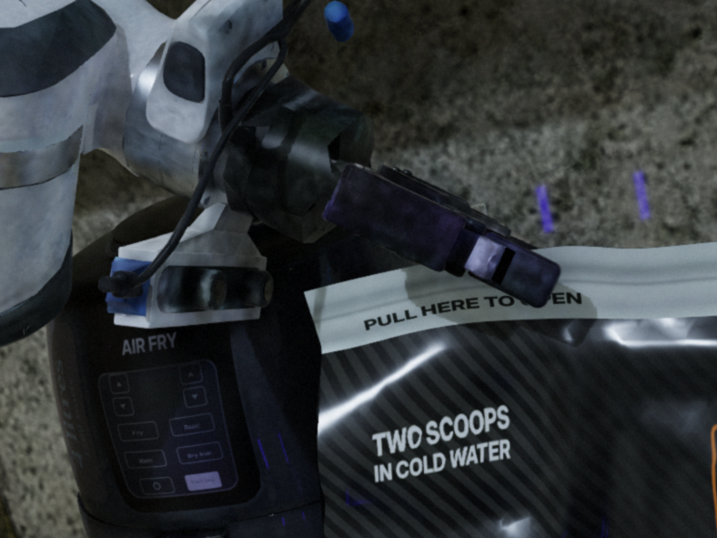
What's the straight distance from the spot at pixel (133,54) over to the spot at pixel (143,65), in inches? 0.4 in.
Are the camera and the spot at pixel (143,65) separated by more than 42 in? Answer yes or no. No.
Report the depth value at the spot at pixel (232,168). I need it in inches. 20.8 in.
